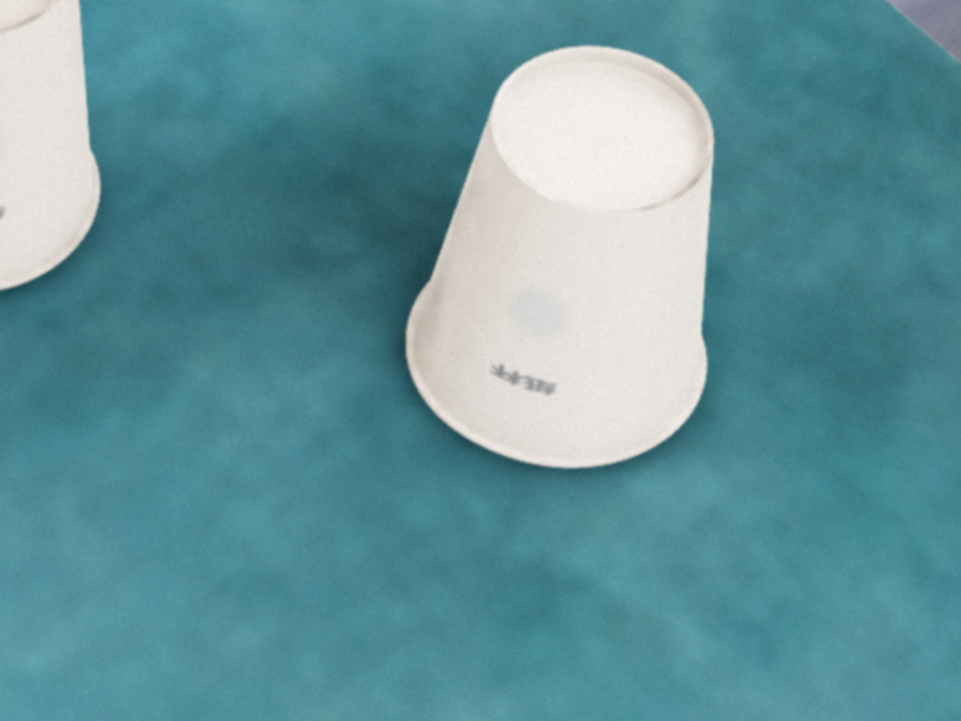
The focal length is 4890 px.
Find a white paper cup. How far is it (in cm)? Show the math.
Location: (574, 134)
Endpoints: (552, 465), (566, 48)
Apparent size = sqrt((566 - 552)^2 + (465 - 48)^2) = 417 px
True size: about 10.2 cm
Depth = focal length * true size / apparent size = 4890 * 10.2 / 417 = 119.6 cm
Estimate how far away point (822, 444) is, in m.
1.19
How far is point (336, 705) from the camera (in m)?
1.13
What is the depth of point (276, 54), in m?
1.26
